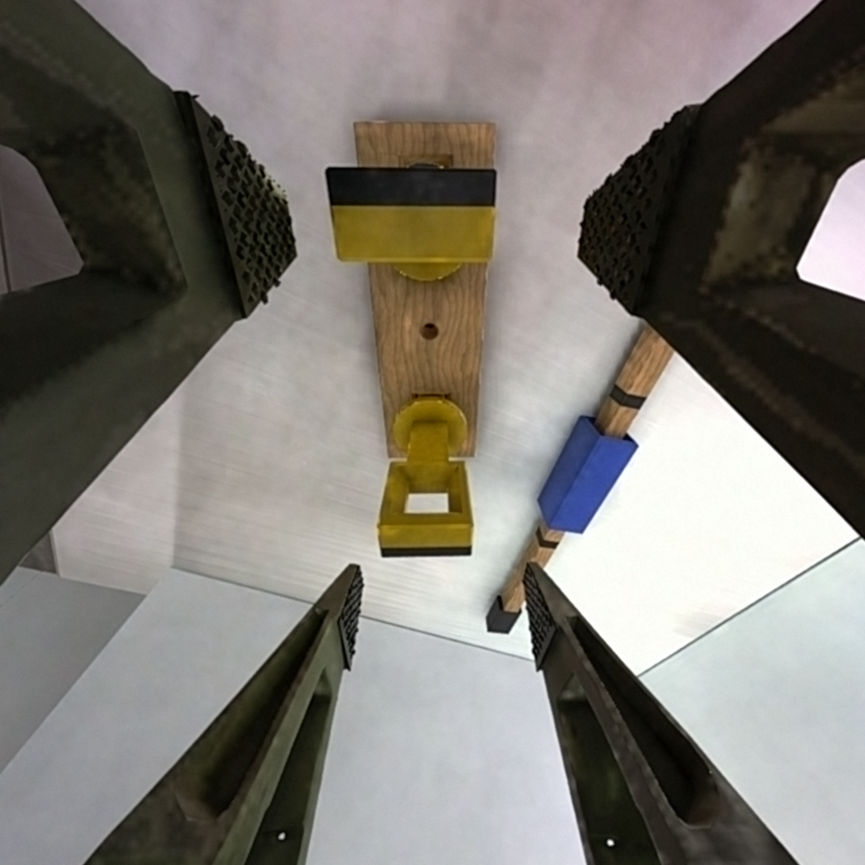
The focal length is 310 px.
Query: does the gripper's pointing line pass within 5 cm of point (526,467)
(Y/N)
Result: N
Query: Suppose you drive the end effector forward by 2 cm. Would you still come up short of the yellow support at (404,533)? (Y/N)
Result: N
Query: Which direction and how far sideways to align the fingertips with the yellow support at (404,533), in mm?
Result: 14 left
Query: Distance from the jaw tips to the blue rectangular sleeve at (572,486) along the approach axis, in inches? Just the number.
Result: 4
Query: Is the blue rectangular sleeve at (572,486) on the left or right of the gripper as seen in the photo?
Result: right
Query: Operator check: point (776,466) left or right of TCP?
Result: right
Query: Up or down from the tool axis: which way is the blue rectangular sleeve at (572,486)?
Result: down
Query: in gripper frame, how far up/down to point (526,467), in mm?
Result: 70 down
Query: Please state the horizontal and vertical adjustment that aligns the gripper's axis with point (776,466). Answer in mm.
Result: 293 right, then 72 down
